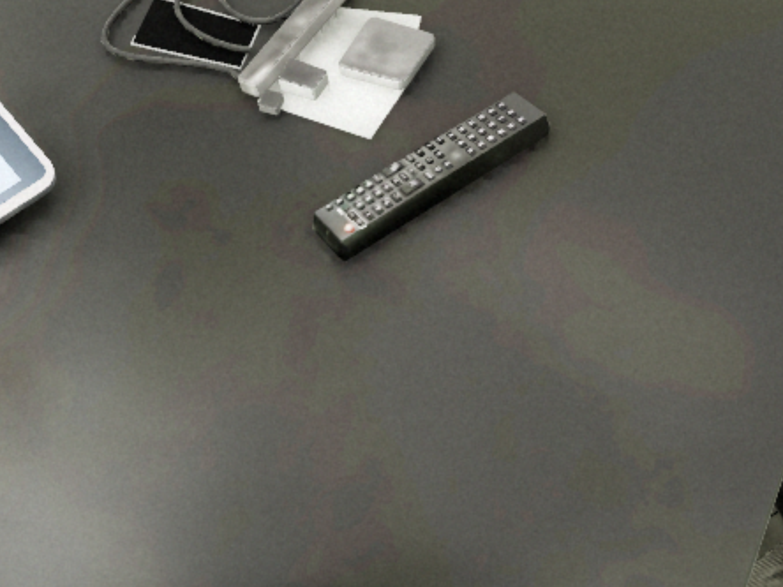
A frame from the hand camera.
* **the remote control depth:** 524 mm.
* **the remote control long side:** 210 mm.
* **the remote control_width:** 48 mm.
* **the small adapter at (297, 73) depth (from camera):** 624 mm.
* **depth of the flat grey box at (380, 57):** 624 mm.
